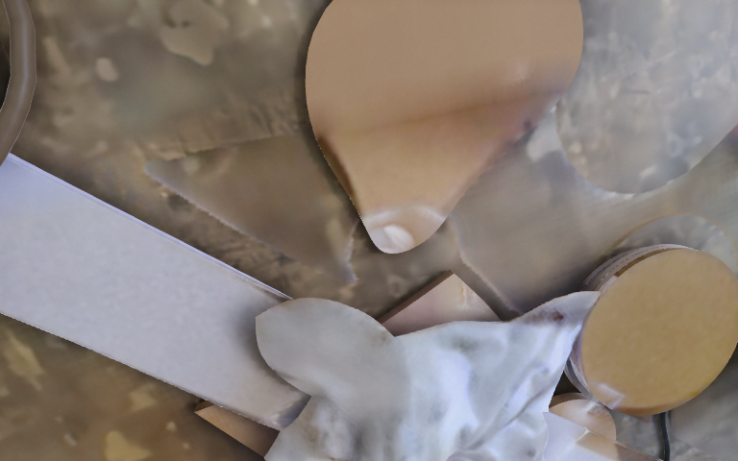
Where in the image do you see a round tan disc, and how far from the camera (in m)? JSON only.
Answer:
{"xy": [653, 369], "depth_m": 0.209}

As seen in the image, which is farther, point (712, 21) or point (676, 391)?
point (676, 391)

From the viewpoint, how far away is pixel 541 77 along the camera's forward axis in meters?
0.177

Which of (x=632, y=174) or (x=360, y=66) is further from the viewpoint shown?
(x=632, y=174)

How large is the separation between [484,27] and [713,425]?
0.281 metres

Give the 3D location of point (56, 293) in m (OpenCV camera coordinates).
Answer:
(-0.123, 0.025, 0.155)

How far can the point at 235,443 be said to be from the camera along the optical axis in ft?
0.656

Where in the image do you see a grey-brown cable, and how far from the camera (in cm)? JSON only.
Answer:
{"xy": [16, 88], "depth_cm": 13.1}

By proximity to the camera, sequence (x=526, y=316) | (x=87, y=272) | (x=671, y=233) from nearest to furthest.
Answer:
(x=87, y=272)
(x=526, y=316)
(x=671, y=233)

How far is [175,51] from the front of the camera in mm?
156

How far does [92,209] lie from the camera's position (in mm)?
150

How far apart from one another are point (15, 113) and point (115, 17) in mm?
51

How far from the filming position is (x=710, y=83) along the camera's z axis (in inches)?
7.63

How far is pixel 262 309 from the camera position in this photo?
0.169m

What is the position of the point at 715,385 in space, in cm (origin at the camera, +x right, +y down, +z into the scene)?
(21.2, 9.5, 24.1)

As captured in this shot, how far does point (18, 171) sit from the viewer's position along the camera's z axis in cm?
14.4

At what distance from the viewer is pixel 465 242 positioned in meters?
0.194

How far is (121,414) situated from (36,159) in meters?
0.120

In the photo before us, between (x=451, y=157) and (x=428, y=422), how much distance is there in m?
0.118
